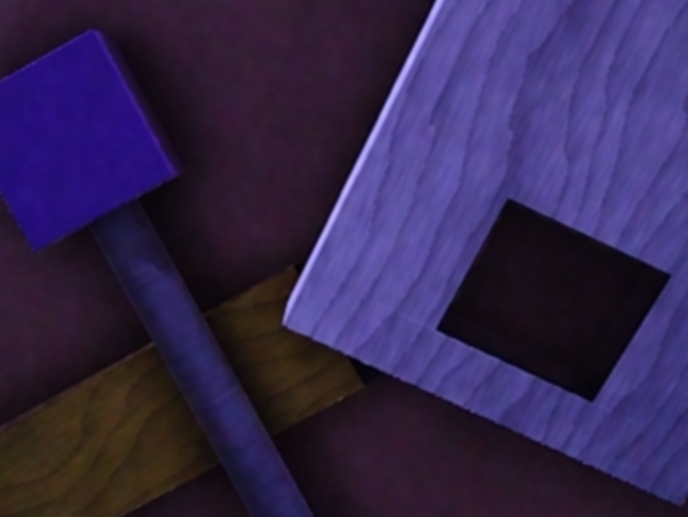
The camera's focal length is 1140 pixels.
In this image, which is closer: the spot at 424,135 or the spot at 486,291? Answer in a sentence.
Of the spot at 424,135 and the spot at 486,291, nearest the camera position is the spot at 424,135.

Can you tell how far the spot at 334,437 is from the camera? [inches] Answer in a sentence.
The depth of the spot at 334,437 is 8.5 inches.

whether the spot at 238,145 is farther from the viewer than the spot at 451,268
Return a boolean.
true

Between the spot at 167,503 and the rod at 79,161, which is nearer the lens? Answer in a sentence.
Between the rod at 79,161 and the spot at 167,503, the lens is nearest to the rod at 79,161.

